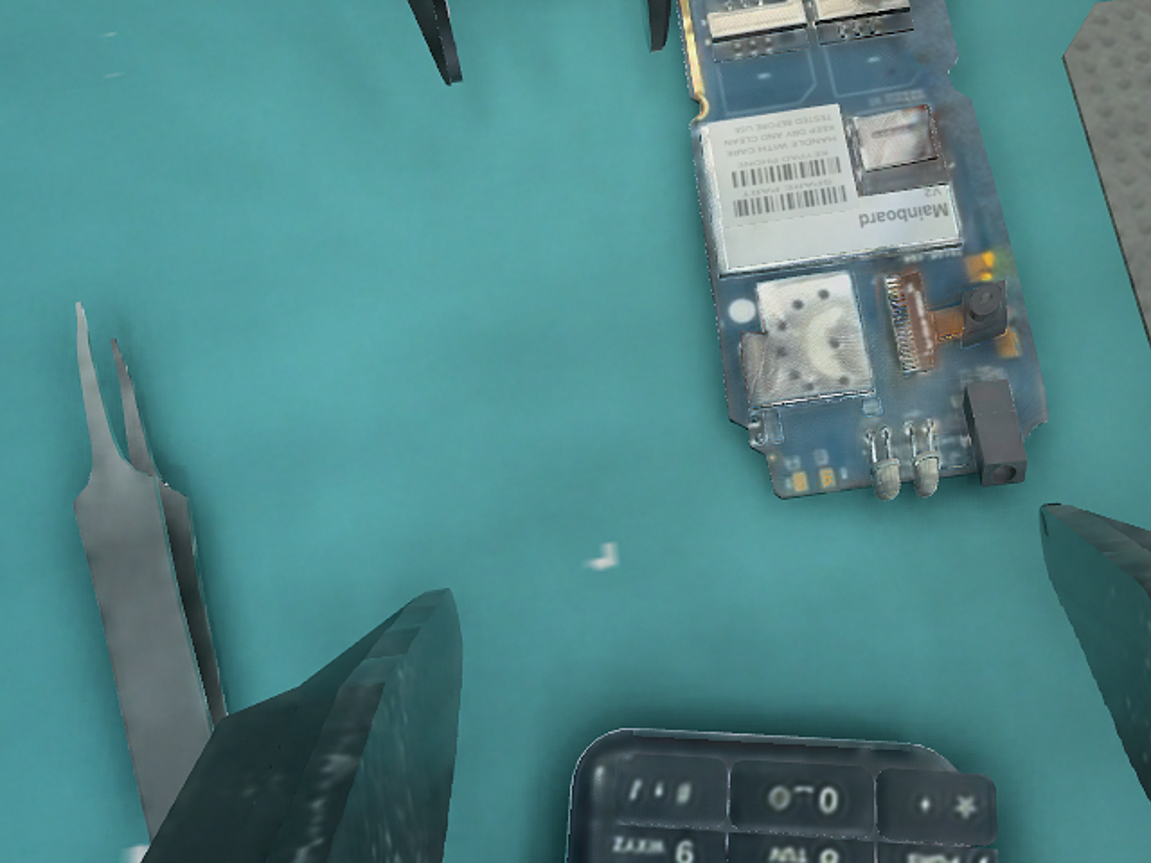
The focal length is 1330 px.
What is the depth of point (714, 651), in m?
0.20
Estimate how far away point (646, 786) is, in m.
0.18
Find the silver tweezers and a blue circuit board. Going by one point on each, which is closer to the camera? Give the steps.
Silver tweezers: pixel (177, 711), depth ≈ 19.4 cm
Blue circuit board: pixel (867, 187), depth ≈ 22.3 cm
Depths: 19.4 < 22.3
Answer: silver tweezers
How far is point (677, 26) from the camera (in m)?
0.24
